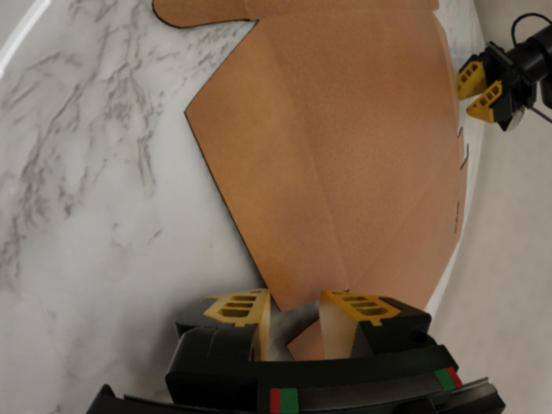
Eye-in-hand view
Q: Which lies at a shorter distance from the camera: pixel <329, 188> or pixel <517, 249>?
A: pixel <329, 188>
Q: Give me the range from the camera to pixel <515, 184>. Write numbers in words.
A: fifty centimetres
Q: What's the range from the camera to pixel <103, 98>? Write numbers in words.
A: eight centimetres
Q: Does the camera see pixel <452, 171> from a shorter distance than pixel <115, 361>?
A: no
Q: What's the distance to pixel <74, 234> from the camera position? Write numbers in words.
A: eight centimetres
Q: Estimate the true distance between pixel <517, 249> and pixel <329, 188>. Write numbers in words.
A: fifty-nine centimetres
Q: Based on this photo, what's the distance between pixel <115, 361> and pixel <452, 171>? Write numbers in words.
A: thirty-seven centimetres
